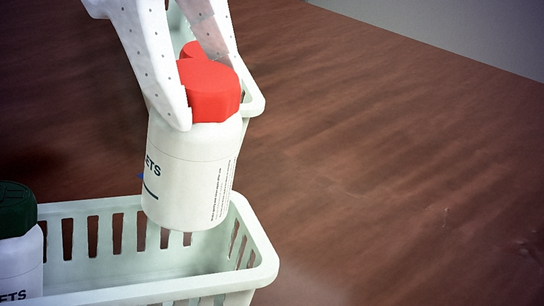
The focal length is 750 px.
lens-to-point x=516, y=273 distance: 50.6cm
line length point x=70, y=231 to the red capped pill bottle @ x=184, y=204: 14.3cm
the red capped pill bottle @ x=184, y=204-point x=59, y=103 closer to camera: the red capped pill bottle @ x=184, y=204
